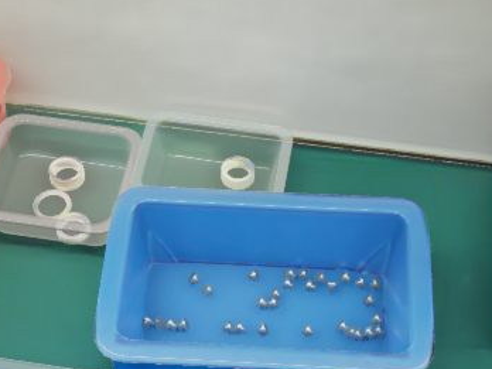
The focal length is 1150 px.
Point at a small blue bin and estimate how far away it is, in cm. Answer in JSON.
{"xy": [260, 239], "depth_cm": 57.2}
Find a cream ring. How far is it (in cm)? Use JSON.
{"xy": [239, 184], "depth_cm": 61.5}
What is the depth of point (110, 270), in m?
0.532
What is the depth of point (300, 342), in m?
0.560
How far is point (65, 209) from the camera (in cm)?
60.9
